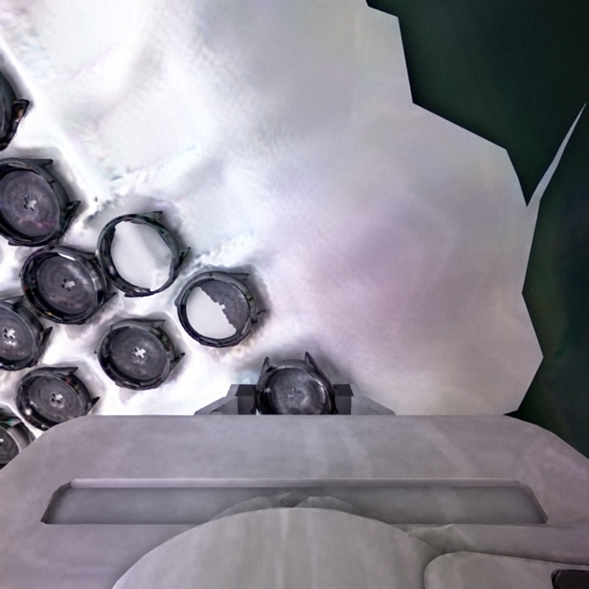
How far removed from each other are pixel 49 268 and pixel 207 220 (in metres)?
0.10

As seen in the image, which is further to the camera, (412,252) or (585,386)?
(585,386)

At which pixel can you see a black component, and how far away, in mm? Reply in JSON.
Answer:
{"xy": [281, 385], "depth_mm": 184}

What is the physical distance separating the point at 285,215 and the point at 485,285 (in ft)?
0.38

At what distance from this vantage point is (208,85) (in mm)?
152

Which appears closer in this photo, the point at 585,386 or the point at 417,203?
the point at 417,203

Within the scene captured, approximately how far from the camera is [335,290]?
17.6cm

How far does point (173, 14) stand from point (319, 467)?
0.656ft

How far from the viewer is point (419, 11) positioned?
158 millimetres

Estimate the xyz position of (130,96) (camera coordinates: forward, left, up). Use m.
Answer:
(0.161, 0.083, 0.100)

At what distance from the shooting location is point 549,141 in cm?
17.2

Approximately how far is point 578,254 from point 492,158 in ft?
0.29

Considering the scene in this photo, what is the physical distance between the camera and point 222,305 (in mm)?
189

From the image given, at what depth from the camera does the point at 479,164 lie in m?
0.16

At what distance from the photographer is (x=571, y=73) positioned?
0.16m

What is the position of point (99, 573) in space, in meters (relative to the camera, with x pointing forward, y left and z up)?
(0.072, 0.044, -0.063)

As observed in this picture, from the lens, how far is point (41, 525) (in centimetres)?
8.4

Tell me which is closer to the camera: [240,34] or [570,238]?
[240,34]
